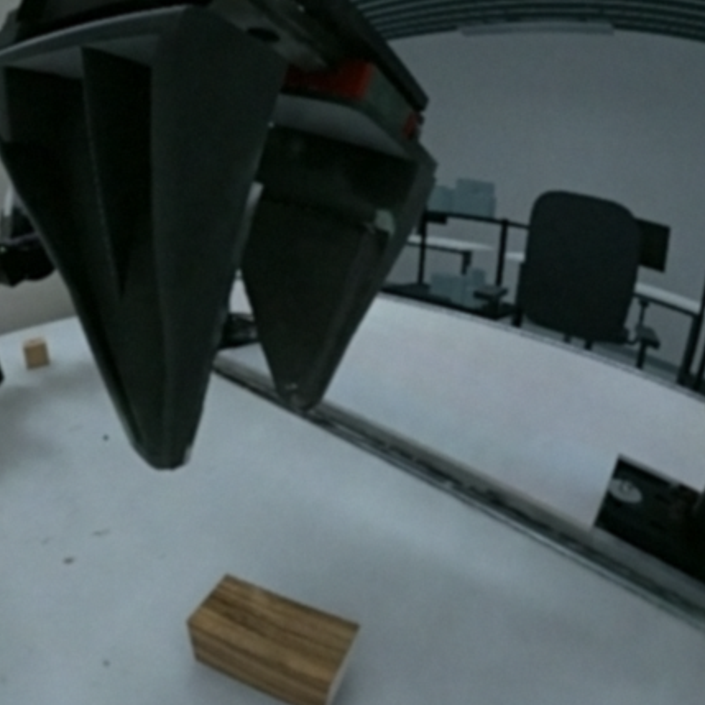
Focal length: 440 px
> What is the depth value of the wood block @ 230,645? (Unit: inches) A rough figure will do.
around 5 inches
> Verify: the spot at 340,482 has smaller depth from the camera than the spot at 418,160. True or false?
false
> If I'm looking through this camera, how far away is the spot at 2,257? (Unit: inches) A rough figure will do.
around 12 inches
